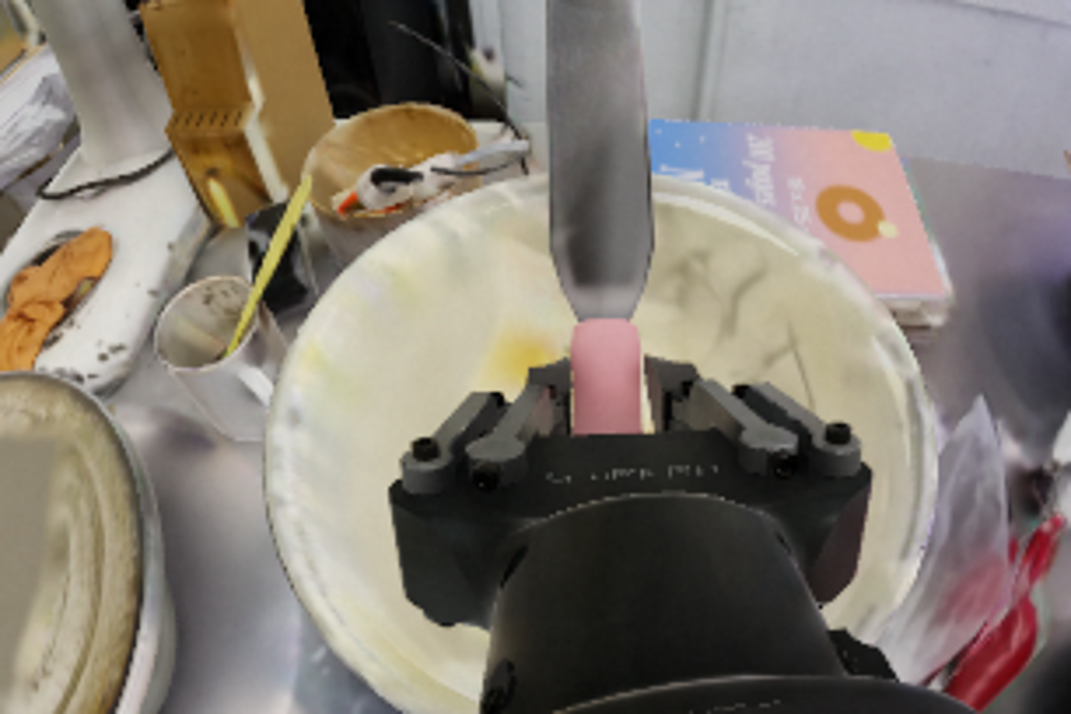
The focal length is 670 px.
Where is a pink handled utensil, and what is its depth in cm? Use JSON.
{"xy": [607, 369], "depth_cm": 22.3}
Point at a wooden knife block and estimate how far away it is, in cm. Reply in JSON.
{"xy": [218, 89], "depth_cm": 48.1}
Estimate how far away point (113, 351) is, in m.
0.444
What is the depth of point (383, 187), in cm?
40.6
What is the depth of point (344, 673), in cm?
32.1
